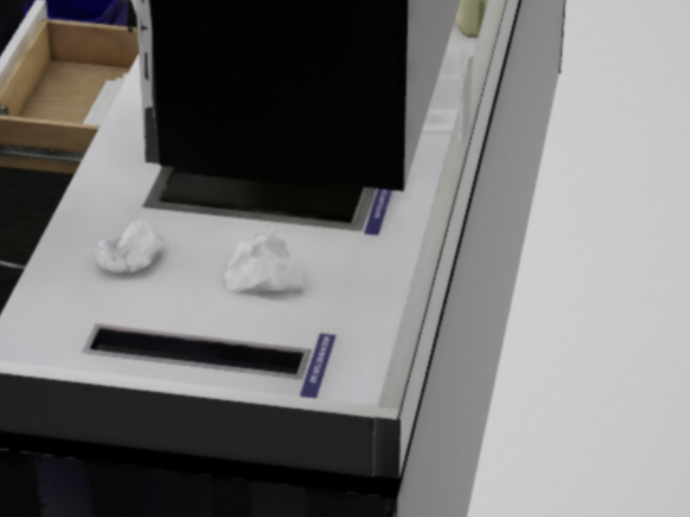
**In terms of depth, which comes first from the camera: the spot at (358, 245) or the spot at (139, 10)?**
the spot at (139, 10)

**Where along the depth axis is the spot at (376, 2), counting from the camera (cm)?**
247 cm

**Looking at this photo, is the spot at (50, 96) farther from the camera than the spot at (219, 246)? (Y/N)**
Y

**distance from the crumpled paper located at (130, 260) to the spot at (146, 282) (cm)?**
4 cm

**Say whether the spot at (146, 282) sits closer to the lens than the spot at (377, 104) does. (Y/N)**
N

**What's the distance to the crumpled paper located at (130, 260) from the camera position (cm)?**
325 cm

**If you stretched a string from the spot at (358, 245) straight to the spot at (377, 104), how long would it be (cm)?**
79 cm

